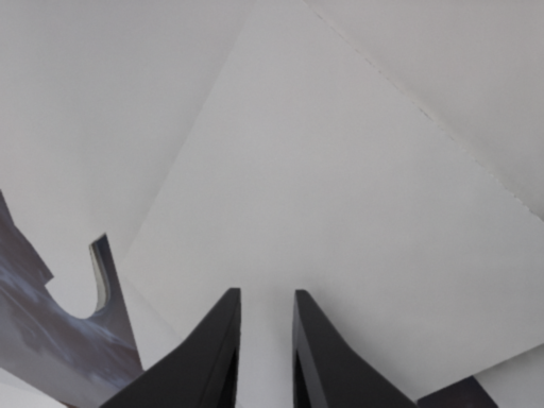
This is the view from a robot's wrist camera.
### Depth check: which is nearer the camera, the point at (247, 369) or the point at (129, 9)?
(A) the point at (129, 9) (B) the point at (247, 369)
A

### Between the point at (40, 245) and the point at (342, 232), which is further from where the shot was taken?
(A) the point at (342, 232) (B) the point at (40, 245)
B

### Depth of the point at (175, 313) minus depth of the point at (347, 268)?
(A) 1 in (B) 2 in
B

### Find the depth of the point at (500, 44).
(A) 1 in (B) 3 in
B

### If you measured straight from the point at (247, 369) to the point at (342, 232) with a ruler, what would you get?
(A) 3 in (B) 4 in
A

